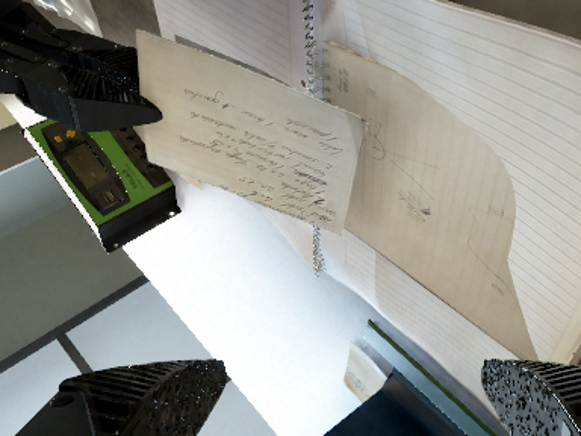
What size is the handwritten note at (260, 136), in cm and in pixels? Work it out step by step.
Real size ≈ 14.7 cm
Opposite edges: (139, 89), (355, 173)
Apparent size = √((355 - 139)² + (173 - 89)²) = 232 px
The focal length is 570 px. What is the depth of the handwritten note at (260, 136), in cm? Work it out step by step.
Distance from the camera = focal length · real size / apparent size = 570 · 14.7 / 232 = 36.1 cm
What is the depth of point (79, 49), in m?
0.372
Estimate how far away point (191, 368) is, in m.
0.161
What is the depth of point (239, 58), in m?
0.453
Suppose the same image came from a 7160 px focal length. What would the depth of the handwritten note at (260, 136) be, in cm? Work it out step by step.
Distance from the camera = focal length · real size / apparent size = 7160 · 14.7 / 232 = 453.7 cm
